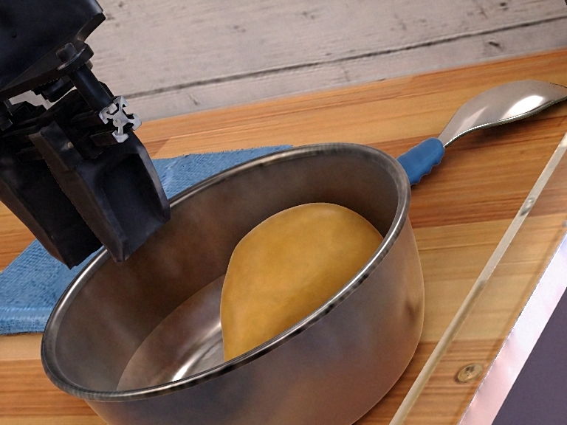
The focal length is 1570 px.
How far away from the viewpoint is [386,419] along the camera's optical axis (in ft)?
1.444

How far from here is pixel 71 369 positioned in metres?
0.469

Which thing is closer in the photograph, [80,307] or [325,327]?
[325,327]

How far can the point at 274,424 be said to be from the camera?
42.6cm

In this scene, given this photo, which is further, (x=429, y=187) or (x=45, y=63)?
(x=429, y=187)

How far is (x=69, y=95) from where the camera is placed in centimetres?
46.9

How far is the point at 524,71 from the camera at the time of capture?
1.930 feet

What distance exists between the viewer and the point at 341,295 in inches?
16.26

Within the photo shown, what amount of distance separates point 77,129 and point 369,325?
10.7 cm

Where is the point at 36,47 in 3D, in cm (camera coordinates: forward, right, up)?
(47.7, -7.5, 5.0)

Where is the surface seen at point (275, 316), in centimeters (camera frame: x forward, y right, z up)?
(46.5, -0.3, -3.1)

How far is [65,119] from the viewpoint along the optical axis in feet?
1.513

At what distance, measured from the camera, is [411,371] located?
45.5 centimetres

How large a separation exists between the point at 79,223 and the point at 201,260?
42 millimetres

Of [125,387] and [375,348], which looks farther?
[125,387]

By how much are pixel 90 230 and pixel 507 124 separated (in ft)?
0.506

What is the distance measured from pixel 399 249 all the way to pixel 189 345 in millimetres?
105
